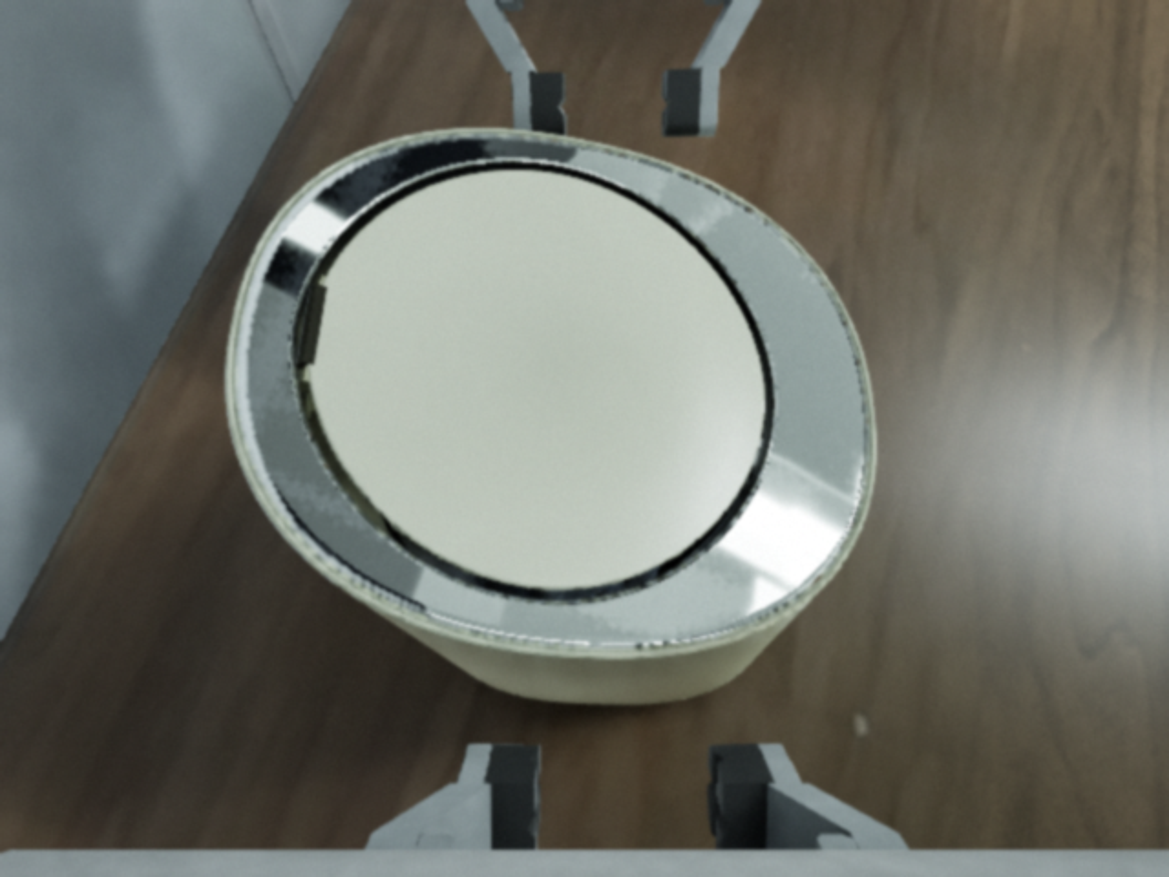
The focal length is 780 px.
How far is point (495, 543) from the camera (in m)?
0.155
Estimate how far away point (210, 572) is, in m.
0.294
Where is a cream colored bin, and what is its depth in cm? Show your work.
Pixel: (477, 282)
Endpoints: (275, 216), (827, 584)
Apparent size = √((827 - 275)² + (584 - 216)²) = 663 px
Actual size ≈ 14.3 cm
Distance from the camera = focal length × actual size / apparent size = 780 × 14.3 / 663 = 16.8 cm
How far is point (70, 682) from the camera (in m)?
0.280
